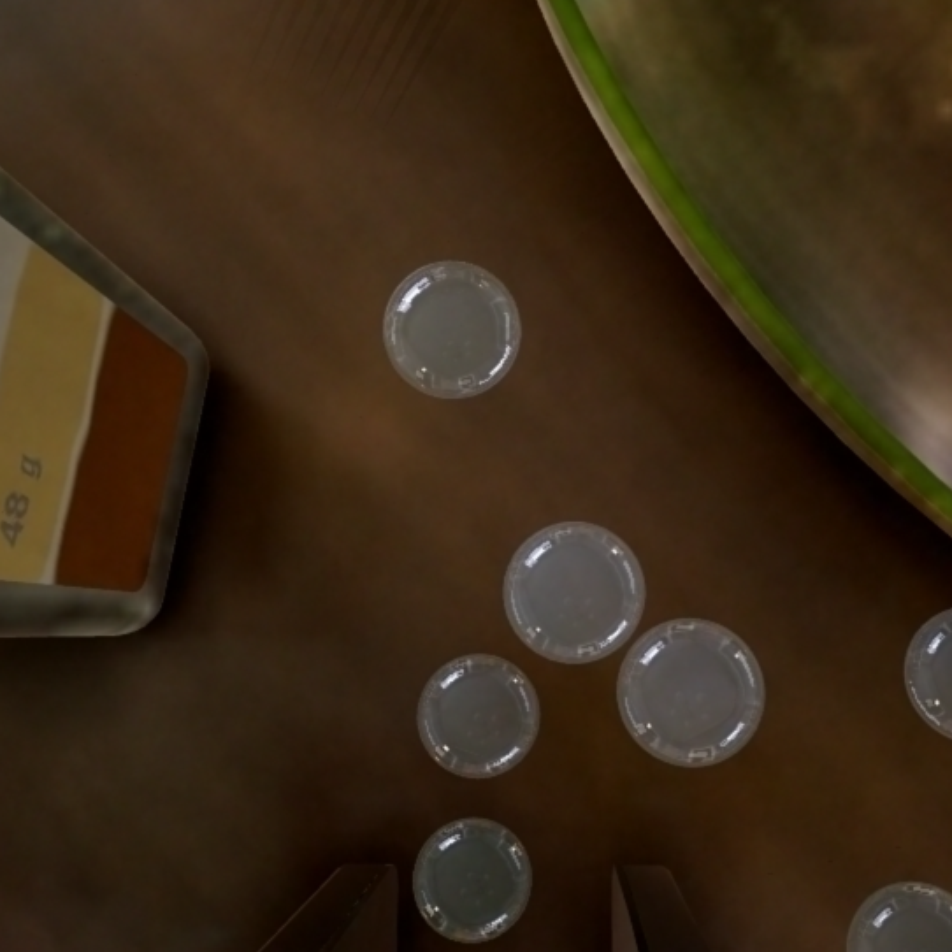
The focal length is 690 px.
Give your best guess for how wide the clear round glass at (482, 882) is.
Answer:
Roughly 15 millimeters.
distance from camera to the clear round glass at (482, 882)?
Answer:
84 millimeters from the camera.
